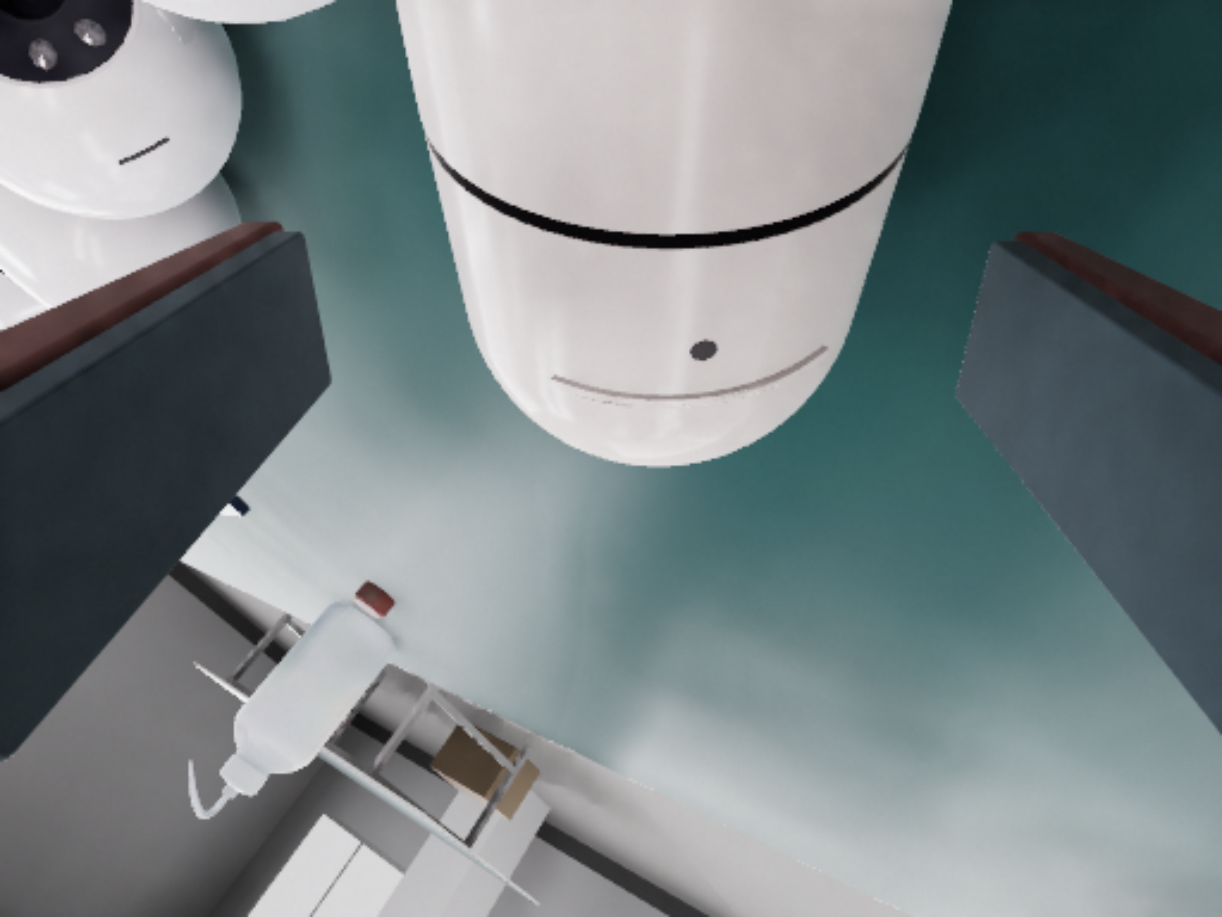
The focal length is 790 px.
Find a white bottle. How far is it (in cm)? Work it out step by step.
Pixel: (285, 743)
Edges: (277, 665), (343, 718)
Apparent size = sqrt((343 - 277)**2 + (718 - 665)**2) = 85 px
Actual size ~ 7.1 cm
Depth = focal length * actual size / apparent size = 790 * 7.1 / 85 = 66.0 cm
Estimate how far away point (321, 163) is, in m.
0.222
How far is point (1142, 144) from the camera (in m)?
0.112
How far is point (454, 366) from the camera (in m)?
0.269
